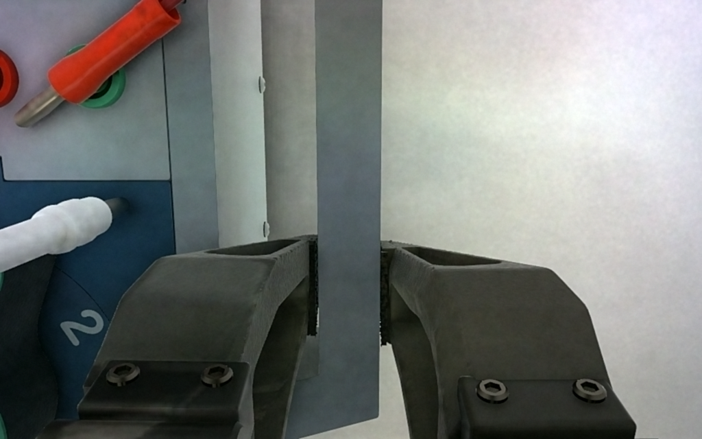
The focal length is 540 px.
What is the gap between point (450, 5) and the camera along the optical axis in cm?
20.1

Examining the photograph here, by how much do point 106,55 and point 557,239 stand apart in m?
0.177

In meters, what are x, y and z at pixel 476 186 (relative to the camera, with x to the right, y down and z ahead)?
(0.049, -0.013, 0.214)

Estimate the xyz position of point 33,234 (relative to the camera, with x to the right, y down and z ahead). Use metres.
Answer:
(-0.049, 0.002, 0.084)

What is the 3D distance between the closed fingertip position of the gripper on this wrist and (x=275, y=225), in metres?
0.069

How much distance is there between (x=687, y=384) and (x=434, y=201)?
13.7 cm

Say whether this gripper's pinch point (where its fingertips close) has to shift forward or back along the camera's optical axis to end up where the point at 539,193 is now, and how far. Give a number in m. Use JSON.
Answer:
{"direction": "forward", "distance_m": 0.063}

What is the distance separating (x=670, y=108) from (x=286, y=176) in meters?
0.152

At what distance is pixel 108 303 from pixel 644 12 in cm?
20.8

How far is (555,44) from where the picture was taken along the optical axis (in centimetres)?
20.5

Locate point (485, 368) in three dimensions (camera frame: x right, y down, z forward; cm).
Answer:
(1.7, 1.9, 6.9)

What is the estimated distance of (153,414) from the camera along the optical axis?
0.204 feet

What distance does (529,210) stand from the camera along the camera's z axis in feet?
0.711

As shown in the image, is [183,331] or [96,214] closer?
[183,331]

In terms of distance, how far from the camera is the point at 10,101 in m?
0.119

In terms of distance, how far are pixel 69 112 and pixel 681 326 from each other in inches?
9.36

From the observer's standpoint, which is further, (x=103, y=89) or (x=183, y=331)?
(x=103, y=89)

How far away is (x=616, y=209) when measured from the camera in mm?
218

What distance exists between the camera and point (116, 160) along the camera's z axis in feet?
0.397

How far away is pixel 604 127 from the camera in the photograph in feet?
0.695

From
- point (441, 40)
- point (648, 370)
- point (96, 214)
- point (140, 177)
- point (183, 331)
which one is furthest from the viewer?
point (648, 370)

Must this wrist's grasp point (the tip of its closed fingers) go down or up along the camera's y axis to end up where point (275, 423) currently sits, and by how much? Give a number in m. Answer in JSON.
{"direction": "down", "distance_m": 0.030}

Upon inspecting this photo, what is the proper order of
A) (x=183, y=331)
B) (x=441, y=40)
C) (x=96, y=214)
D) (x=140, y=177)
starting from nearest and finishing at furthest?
(x=183, y=331) → (x=96, y=214) → (x=140, y=177) → (x=441, y=40)

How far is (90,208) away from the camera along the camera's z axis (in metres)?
0.100

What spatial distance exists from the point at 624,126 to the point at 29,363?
0.211m

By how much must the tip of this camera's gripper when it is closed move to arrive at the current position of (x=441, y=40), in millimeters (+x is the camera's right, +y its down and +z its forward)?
(35, -78, 51)

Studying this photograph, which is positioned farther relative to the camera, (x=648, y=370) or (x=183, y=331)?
(x=648, y=370)
